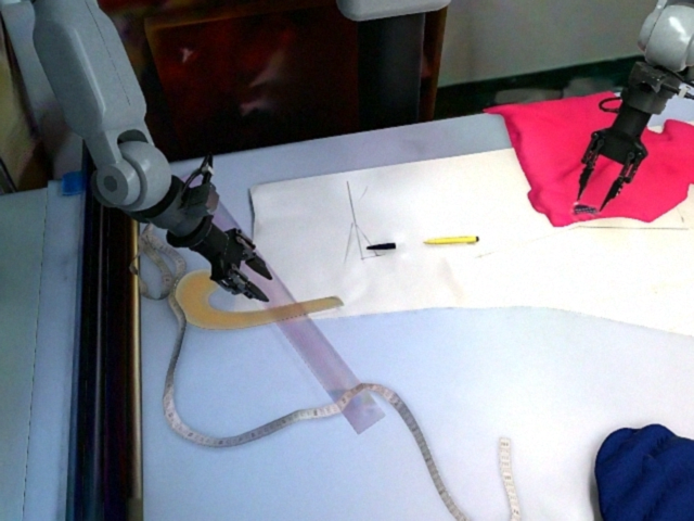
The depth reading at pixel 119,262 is 1.28m.
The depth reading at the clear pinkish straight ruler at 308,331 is 1.20m.
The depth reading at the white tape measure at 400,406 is 1.11m.
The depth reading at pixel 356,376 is 1.15m.
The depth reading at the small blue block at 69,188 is 1.39m.
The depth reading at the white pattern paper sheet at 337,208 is 1.34m.
